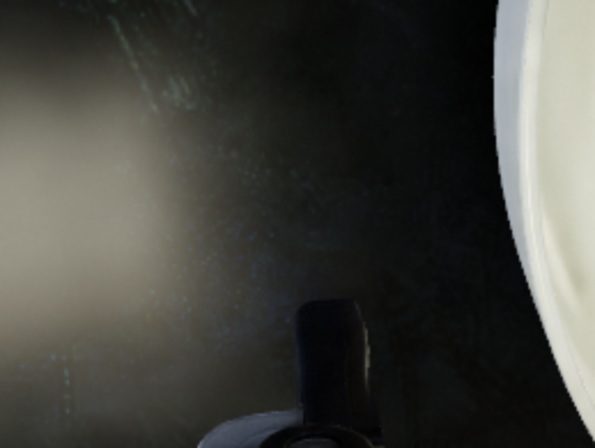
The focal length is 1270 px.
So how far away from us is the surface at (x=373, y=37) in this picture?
282 millimeters
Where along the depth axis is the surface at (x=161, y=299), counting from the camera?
291 millimeters
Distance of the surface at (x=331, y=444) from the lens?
123 millimeters
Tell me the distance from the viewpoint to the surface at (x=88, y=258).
285 millimeters
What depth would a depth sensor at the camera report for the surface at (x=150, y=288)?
290 millimeters
